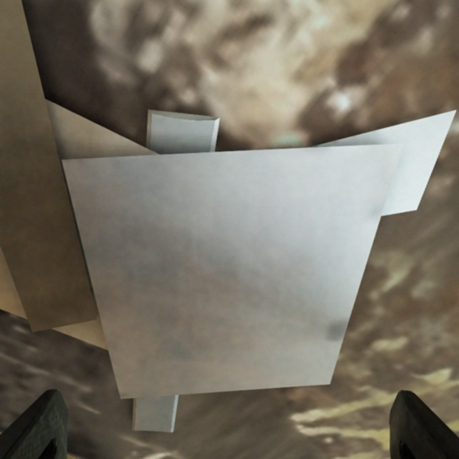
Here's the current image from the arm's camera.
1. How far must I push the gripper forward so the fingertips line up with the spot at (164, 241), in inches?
0.7 in.
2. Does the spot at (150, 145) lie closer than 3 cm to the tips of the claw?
Nope.
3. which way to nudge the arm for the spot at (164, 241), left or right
Left.
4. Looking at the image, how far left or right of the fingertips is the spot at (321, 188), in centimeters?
2.4 cm to the right.
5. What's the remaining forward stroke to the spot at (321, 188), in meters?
0.020 m.
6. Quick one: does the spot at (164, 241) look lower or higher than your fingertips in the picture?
Higher.
